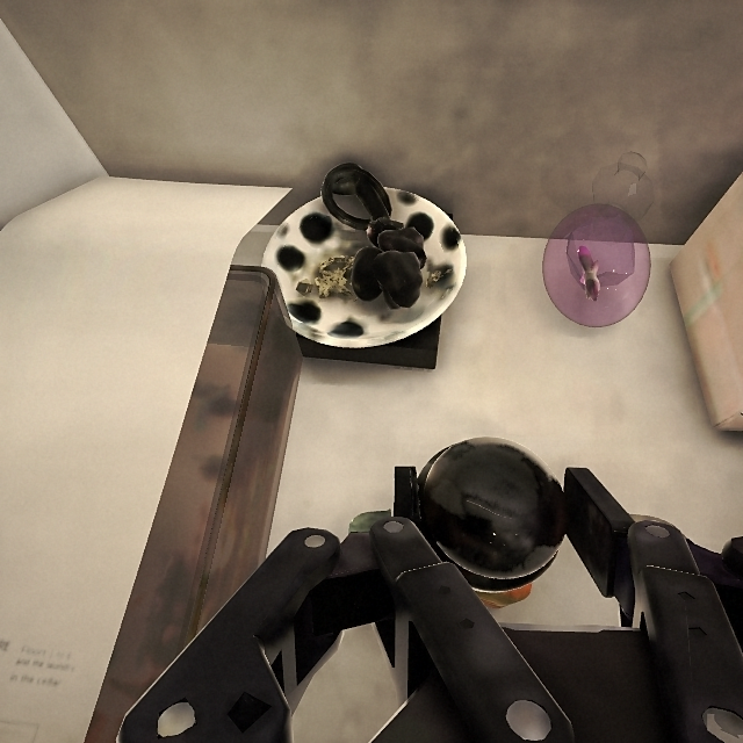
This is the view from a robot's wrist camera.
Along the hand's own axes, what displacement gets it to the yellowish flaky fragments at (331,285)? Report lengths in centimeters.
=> left 6.4, up 6.4, forward 9.2
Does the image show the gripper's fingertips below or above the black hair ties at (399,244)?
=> below
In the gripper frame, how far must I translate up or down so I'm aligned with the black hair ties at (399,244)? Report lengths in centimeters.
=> up 8.3
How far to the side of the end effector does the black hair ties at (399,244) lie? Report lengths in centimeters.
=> left 3.0
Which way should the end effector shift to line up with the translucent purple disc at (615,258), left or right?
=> right
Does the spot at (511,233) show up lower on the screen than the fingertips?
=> no
